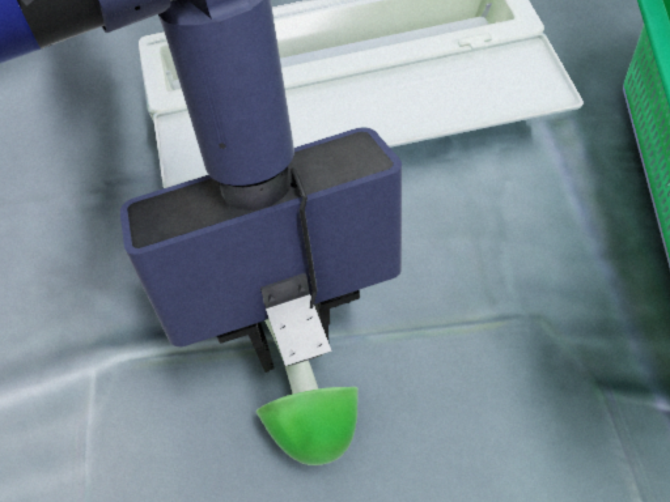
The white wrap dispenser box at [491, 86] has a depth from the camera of 46.6 centimeters.
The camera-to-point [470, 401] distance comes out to 43.9 centimeters.
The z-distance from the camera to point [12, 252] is 45.0 centimeters.
